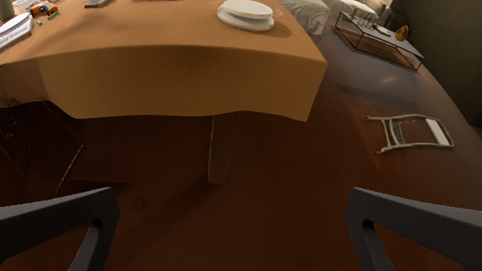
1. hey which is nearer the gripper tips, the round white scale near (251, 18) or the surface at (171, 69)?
Closest is the surface at (171, 69).
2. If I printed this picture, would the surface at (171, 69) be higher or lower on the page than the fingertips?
In the picture, the surface at (171, 69) appears higher than the fingertips.
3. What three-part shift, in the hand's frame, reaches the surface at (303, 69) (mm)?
The move is 133 millimetres right, 49 millimetres up and 343 millimetres forward.
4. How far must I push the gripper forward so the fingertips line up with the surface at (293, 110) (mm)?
Estimated 400 millimetres.
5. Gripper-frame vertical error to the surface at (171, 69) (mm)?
The gripper's vertical error to the surface at (171, 69), expressed in its own frame, is 49 millimetres up.
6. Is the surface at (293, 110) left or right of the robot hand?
Hmm, right.
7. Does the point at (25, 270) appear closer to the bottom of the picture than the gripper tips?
Yes.
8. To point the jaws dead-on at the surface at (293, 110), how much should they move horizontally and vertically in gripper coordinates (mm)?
The alignment correction needed for the surface at (293, 110) in the gripper's own frame is 133 millimetres right and 43 millimetres down.
